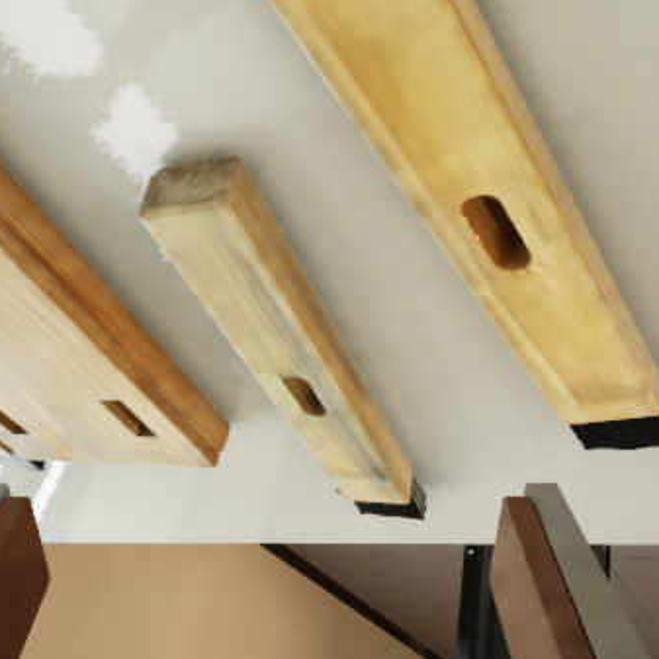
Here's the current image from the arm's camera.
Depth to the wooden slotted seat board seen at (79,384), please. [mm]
305
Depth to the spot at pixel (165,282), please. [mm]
273
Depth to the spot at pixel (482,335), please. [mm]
258
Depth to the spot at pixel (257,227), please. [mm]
213
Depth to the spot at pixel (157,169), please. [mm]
222
